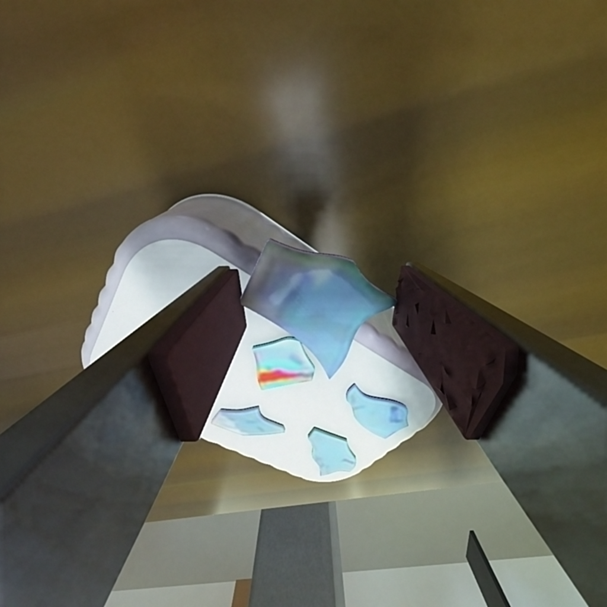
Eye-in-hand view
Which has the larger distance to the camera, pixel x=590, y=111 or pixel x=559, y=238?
Pixel x=559, y=238 lies farther out.
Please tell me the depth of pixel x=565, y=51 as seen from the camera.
130 millimetres or so.
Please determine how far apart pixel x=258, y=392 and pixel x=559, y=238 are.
Approximately 244 millimetres.
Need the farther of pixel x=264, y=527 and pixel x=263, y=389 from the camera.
Pixel x=264, y=527 lies farther out.
